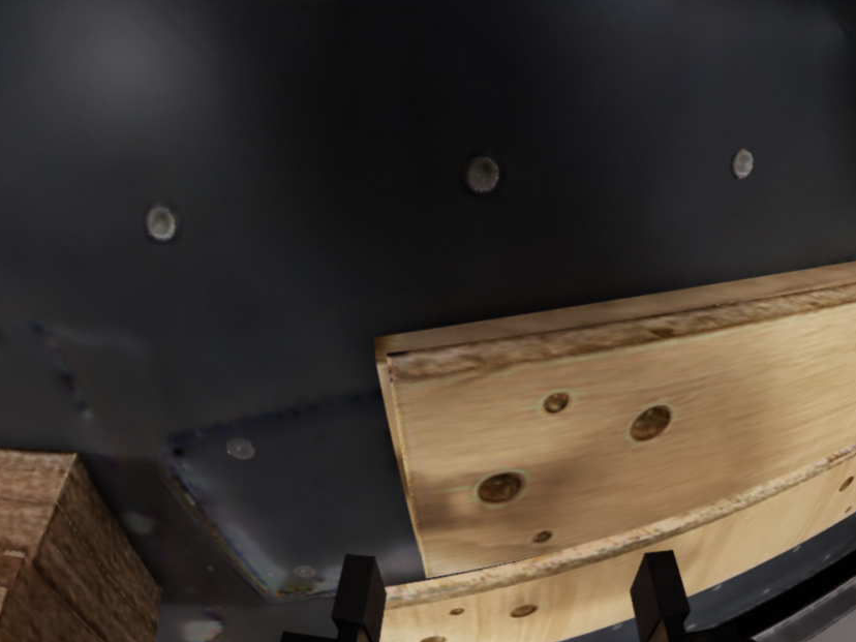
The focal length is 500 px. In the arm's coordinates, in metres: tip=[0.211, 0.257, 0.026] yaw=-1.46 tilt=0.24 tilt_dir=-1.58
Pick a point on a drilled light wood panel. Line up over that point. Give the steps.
Drilled light wood panel: pixel (770, 394)
Spot straight below the gripper: (474, 469)
Gap right in the picture ≈ 0.107 m
Gap up in the picture ≈ 0.003 m
Picture right, in the arm's axes = (cos(yaw), sin(yaw)) = (cos(-1.46), sin(-1.46)) = (0.111, -0.994)
Picture up, in the arm's axes = (-sin(yaw), cos(yaw)) = (0.994, 0.111)
Move = gap right · picture right + gap up · picture up = 0.107 · (0.111, -0.994) + 0.003 · (0.994, 0.111) = (0.015, -0.106) m
New position = tip + move = (0.211, 0.257) + (0.015, -0.106) = (0.226, 0.151) m
Length of the move = √(0.015² + (-0.106)²) = 0.107 m
Lined up to begin with (within 0.02 m)? 0.107 ≥ 0.02, so no
